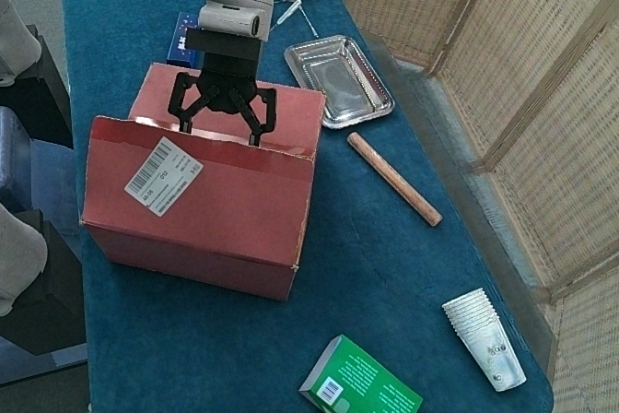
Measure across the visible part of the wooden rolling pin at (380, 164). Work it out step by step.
Physical size ≈ 24.4 cm
Edges: (350, 134), (438, 222)
Size in the image = √((438 − 350)² + (222 − 134)²) = 124 px
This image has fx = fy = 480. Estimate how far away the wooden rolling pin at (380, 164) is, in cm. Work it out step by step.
Distance from the camera = focal length × physical size ÷ size in the image = 480 × 24.4 ÷ 124 = 94.5 cm
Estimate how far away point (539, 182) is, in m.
1.609
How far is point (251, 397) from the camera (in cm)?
74.3
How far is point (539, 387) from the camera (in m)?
0.773
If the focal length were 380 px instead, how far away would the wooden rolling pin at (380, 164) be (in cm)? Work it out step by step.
Distance from the camera = focal length × physical size ÷ size in the image = 380 × 24.4 ÷ 124 = 74.8 cm
